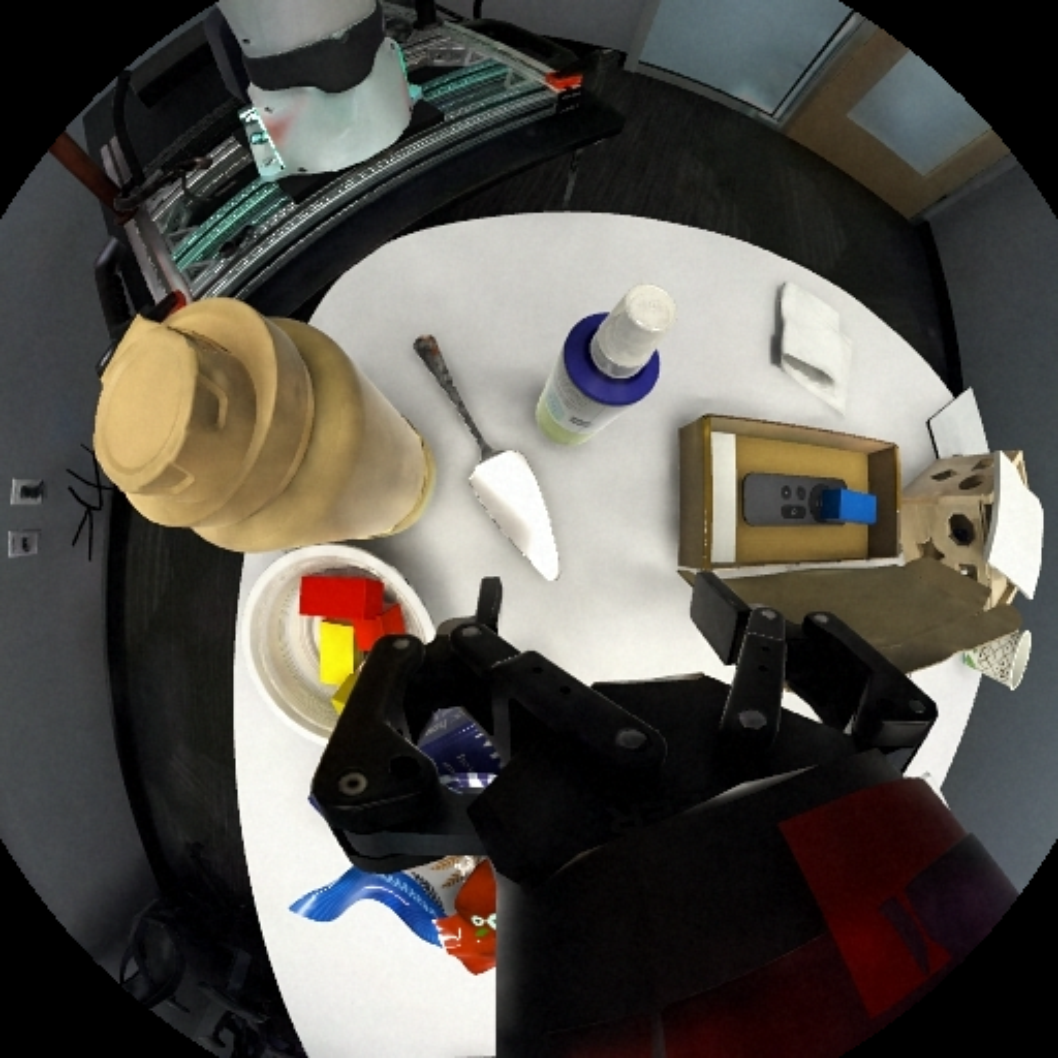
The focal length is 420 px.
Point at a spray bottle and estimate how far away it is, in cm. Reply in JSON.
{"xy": [594, 381], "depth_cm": 19.3}
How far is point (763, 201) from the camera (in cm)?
115.6
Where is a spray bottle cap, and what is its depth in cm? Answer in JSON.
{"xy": [649, 319], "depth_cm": 14.1}
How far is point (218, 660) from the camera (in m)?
1.038
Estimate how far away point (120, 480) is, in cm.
6.3
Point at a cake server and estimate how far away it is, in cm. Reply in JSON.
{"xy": [503, 496], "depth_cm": 31.6}
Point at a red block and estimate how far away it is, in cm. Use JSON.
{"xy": [366, 602], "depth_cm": 26.9}
